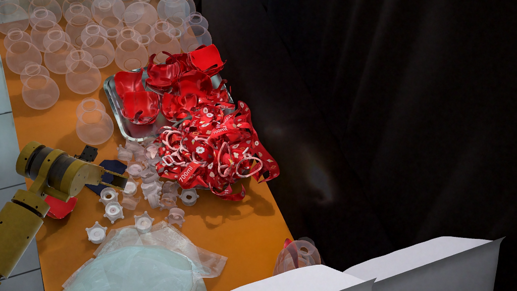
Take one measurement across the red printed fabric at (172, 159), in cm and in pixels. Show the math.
Real size ≈ 9.2 cm
Edge pixels: (156, 170), (186, 151)
Size in the image = √((186 - 156)² + (170 - 151)²) = 36 px
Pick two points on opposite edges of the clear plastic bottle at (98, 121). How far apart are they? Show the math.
Real size ≈ 9.4 cm
Edge pixels: (76, 121), (112, 121)
Size in the image = 112 - 76 = 36 px
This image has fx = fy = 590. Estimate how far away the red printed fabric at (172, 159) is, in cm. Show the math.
Distance from the camera = focal length · real size / size in the image = 590 · 9.2 / 36 = 150.8 cm
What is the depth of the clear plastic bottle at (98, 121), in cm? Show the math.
Distance from the camera = focal length · real size / size in the image = 590 · 9.4 / 36 = 154.1 cm
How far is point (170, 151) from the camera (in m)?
1.594
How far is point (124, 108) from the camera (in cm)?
163.9
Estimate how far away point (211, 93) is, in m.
1.704
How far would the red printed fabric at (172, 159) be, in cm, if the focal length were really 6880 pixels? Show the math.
Distance from the camera = focal length · real size / size in the image = 6880 · 9.2 / 36 = 1758.2 cm
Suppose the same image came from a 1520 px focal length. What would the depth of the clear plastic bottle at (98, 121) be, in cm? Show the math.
Distance from the camera = focal length · real size / size in the image = 1520 · 9.4 / 36 = 396.9 cm
